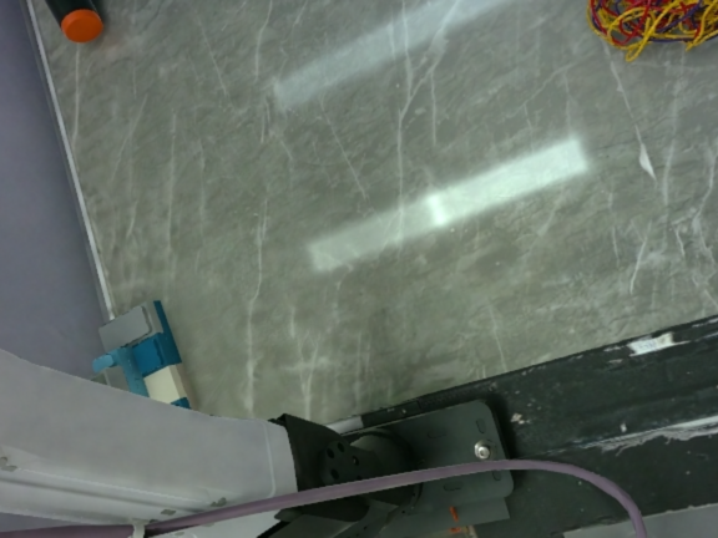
What's the depth to the spot at pixel 18,455? Give it in centimeters. Answer: about 26.5 cm
Camera-to-spot at pixel 14,310 range? Give it in centimeters. Answer: about 61.6 cm
Which is the far one, the spot at pixel 516,333 or the spot at pixel 309,133? Answer: the spot at pixel 309,133
